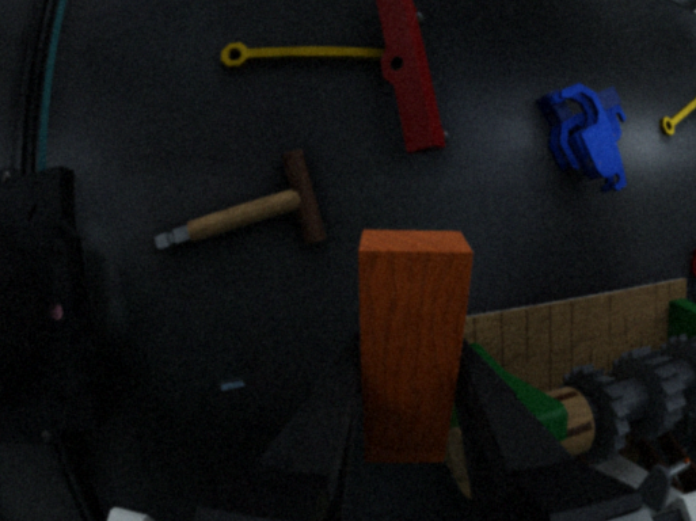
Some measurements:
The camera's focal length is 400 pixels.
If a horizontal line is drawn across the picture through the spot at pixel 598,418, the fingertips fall above it.
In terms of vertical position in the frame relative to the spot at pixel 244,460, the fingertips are further up.
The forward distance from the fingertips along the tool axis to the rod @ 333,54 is 21.3cm.
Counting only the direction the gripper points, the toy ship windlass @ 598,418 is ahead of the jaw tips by 1.6cm.
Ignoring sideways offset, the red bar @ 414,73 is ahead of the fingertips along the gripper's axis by 18.4cm.
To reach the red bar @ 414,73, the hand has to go right.
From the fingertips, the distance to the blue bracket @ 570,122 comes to 26.5cm.
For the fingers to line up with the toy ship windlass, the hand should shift 12.2cm to the right.
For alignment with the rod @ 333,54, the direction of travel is left.
